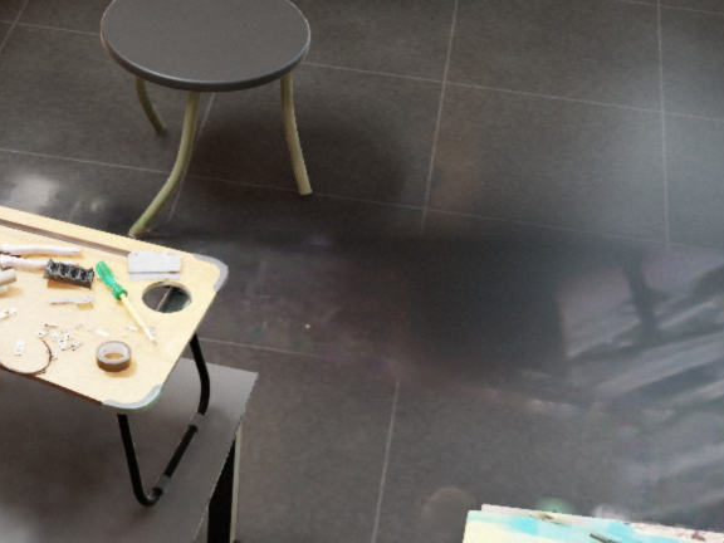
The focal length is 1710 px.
distance from camera to the black ribbed block at [71, 274], in feet?
Answer:
9 ft
I want to know how far the black tape roll at [112, 347] is from the camera. Give it in feet.
Answer:
9 ft
what depth is the green screwdriver at [108, 273] at
Give it in feet.
Answer:
9 ft
The point at [117, 11] or the grey metal cover plate at [161, 265]: which one is nearer the camera?
Answer:
The grey metal cover plate at [161, 265]
which is nearer, the point at [249, 199] or the point at [646, 473]
Answer:
The point at [646, 473]
Looking at this photo, what's the depth of the point at [127, 396], in feet?
Answer:
8 ft
